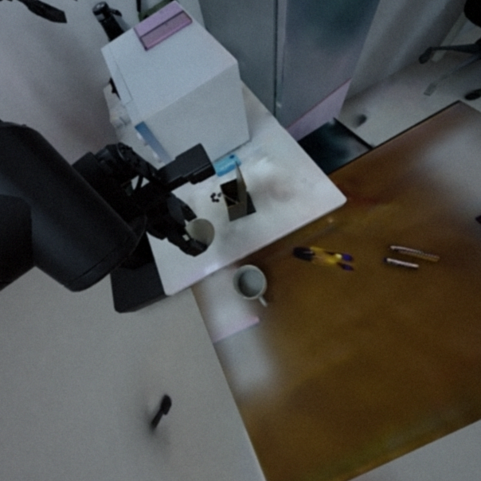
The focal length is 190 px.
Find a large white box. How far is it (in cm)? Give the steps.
Pixel: (174, 101)
Endpoints: (130, 118), (233, 57)
Span in the image = √((233 - 130)² + (118 - 57)²) = 120 px
Physical span ≈ 29.3 cm
Distance from the camera = focal length × physical span / span in the image = 190 × 29.3 / 120 = 46.4 cm
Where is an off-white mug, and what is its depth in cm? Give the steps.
Pixel: (244, 276)
Endpoints: (233, 286), (266, 285)
Span in the image = √((266 - 233)² + (286 - 285)²) = 33 px
Physical span ≈ 8.8 cm
Distance from the camera = focal length × physical span / span in the image = 190 × 8.8 / 33 = 50.7 cm
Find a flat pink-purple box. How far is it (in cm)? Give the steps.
Pixel: (149, 39)
Endpoints: (138, 39), (184, 11)
Span in the image = √((184 - 138)² + (39 - 11)²) = 54 px
Physical span ≈ 16.4 cm
Distance from the camera = focal length × physical span / span in the image = 190 × 16.4 / 54 = 57.7 cm
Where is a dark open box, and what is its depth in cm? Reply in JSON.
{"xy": [245, 201], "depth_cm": 51.4}
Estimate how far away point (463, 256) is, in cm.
45.8
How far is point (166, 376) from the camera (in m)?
1.180
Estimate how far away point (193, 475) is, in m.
0.994
